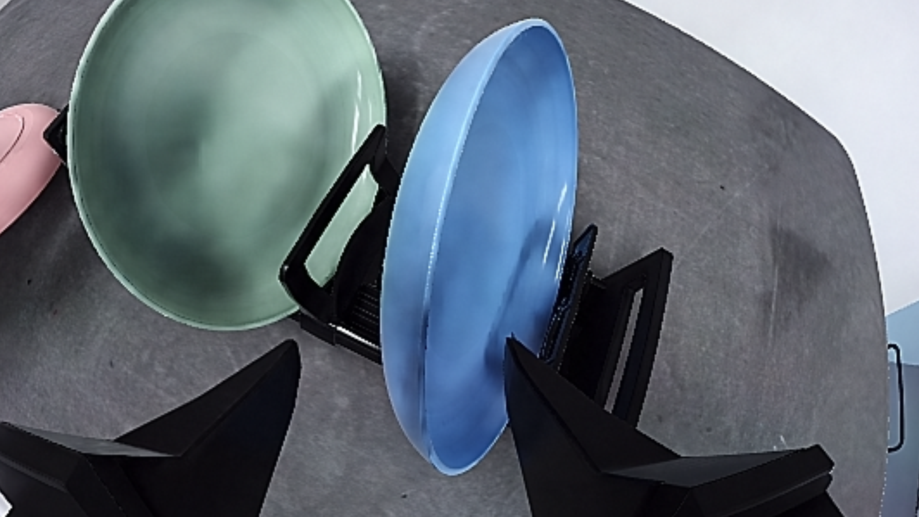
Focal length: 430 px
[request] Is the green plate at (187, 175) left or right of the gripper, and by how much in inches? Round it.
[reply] Approximately 4 inches left.
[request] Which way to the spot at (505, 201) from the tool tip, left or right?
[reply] Right!
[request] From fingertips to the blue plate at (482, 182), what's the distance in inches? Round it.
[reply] roughly 4 inches
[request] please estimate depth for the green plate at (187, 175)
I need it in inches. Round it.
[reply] I'd estimate 7 inches.
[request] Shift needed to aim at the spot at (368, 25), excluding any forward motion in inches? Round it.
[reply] Shift it 2 inches left and 5 inches up.
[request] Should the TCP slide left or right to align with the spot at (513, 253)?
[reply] Looks like right.
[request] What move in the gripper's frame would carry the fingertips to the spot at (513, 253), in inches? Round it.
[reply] Shift 2 inches right, 1 inch down and 5 inches forward.
